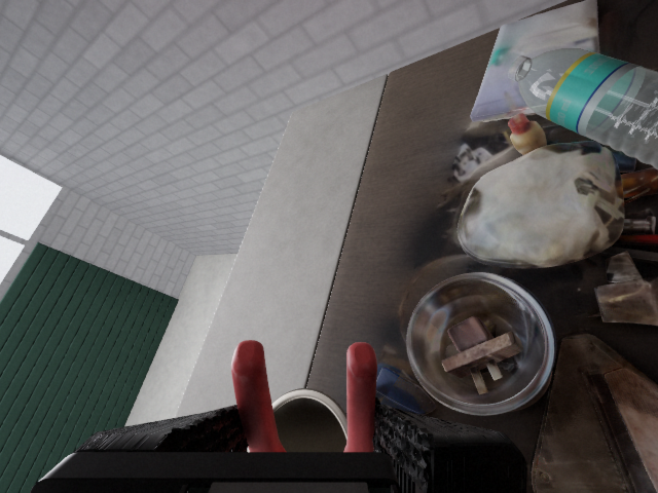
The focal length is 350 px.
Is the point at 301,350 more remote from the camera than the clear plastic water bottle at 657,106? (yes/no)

yes

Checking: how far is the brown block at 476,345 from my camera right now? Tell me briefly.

Roughly 14.1 inches from the viewpoint.

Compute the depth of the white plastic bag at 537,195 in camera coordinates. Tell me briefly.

Roughly 15.3 inches from the viewpoint.

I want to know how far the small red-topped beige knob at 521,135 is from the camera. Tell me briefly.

19.4 inches from the camera.

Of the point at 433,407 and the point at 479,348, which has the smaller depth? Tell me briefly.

The closer one is the point at 479,348.

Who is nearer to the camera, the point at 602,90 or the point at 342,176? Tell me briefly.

the point at 602,90

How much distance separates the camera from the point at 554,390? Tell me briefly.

Roughly 14.2 inches.

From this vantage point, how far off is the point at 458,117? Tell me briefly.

That's 24.9 inches.

